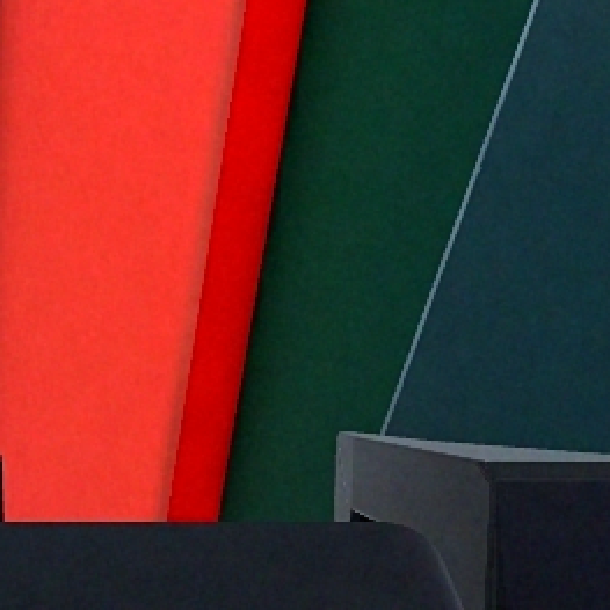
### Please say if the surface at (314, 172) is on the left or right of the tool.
Right

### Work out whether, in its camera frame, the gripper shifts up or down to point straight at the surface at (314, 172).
Up

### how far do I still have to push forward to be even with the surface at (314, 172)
12.1 centimeters

